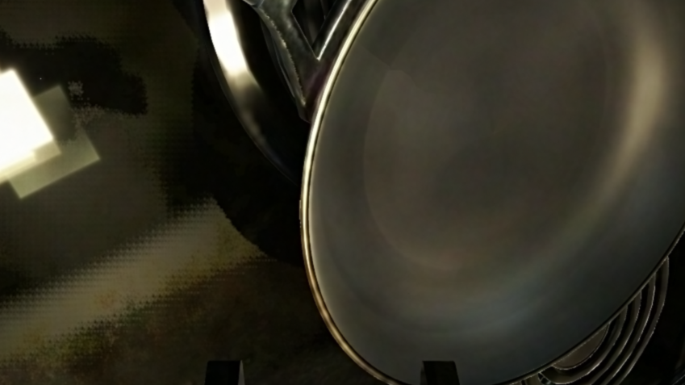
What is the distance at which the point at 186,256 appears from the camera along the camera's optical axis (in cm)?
25.2

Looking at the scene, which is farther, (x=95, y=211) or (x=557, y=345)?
(x=557, y=345)

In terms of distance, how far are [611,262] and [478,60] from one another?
0.13 meters

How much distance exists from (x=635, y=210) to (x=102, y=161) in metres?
0.24

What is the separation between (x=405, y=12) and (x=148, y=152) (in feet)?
0.34

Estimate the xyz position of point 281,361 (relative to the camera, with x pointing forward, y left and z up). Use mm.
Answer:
(298, 27, -76)

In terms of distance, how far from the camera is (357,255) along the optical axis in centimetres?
26.4

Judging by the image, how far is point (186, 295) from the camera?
259 millimetres

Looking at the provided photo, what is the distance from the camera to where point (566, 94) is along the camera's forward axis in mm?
293

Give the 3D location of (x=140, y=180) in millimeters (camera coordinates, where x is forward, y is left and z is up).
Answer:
(231, 71, 4)

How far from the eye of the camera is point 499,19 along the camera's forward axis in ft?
0.85

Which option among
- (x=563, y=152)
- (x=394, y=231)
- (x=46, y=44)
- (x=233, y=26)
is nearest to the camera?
(x=46, y=44)

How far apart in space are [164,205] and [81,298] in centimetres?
4.5

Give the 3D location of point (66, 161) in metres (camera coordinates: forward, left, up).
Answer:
(0.216, 0.091, 0.010)

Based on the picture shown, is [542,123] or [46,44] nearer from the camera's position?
[46,44]

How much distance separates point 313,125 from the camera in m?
0.20

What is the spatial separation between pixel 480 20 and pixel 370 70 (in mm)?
51

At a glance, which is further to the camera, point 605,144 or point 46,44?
point 605,144

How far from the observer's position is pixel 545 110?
29.0 cm

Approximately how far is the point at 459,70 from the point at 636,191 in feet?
0.40

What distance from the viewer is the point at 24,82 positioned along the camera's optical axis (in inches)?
7.89

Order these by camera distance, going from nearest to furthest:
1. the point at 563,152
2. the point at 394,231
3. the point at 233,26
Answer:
the point at 233,26
the point at 394,231
the point at 563,152

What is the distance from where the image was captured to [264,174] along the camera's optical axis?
0.26 m
